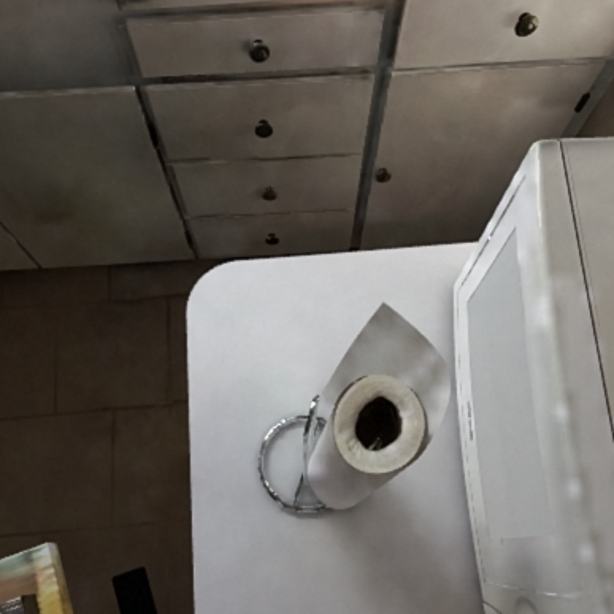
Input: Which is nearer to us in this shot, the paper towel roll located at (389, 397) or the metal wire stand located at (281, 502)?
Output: the paper towel roll
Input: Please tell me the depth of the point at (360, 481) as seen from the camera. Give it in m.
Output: approx. 0.48 m
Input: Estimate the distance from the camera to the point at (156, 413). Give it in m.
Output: approx. 1.52 m
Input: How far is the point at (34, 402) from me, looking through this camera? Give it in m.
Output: approx. 1.52 m
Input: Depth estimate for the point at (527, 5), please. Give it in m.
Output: approx. 1.00 m
